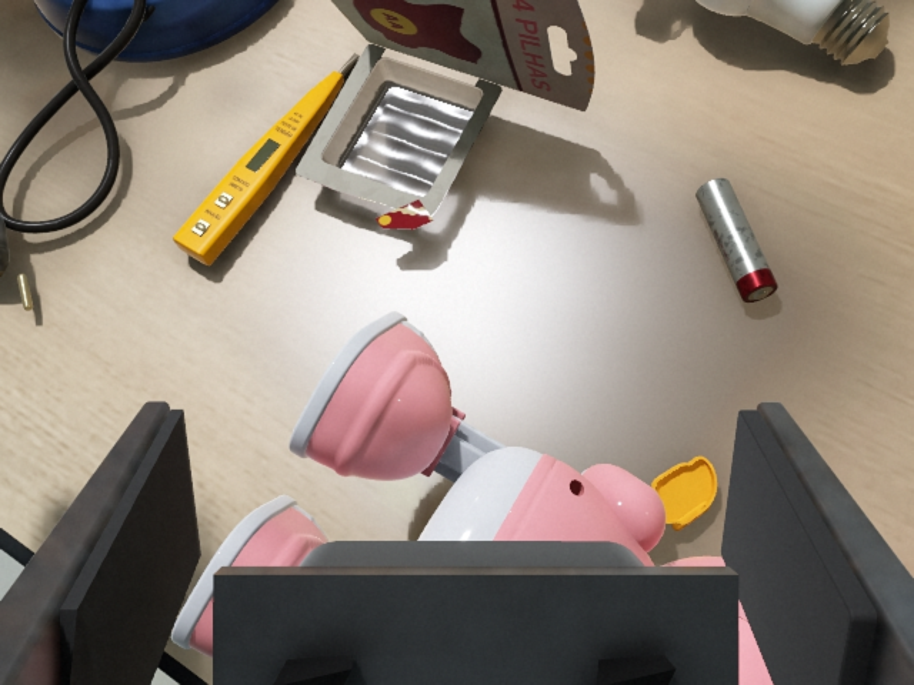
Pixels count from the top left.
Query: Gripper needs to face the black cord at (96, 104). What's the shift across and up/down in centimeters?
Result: left 16.2 centimetres and up 0.4 centimetres
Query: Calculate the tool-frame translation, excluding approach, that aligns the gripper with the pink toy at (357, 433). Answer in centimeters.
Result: left 2.7 centimetres and down 4.1 centimetres
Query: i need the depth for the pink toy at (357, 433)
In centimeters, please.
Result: approximately 27.0 centimetres
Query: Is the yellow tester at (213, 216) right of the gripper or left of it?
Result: left
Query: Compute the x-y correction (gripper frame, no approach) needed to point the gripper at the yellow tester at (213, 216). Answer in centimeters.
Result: left 10.4 centimetres and down 3.5 centimetres
